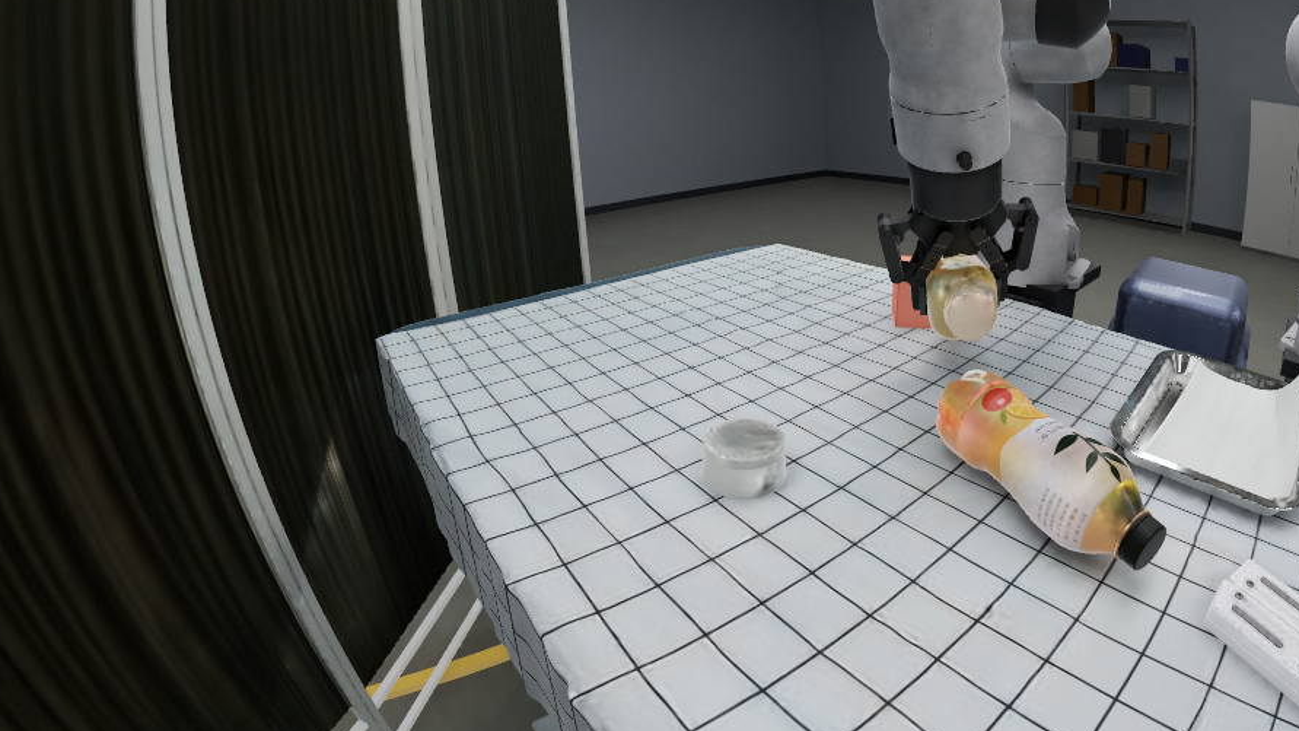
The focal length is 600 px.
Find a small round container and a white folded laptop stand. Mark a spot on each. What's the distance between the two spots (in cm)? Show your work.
Small round container: pixel (729, 486), depth ~ 39.0 cm
White folded laptop stand: pixel (1237, 596), depth ~ 17.7 cm
Offset across the image ~ 27.2 cm
Depth offset = 39.0 - 17.7 = 21.3 cm
Distance = sqrt(offset across the image**2 + depth offset**2) = sqrt(27.2**2 + 21.3**2) = 34.5 cm
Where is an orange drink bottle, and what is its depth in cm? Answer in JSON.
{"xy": [1070, 470], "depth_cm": 27.2}
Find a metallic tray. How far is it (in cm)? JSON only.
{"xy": [1126, 434], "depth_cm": 35.6}
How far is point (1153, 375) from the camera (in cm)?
41.5
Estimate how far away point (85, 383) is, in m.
0.397
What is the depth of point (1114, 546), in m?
0.238
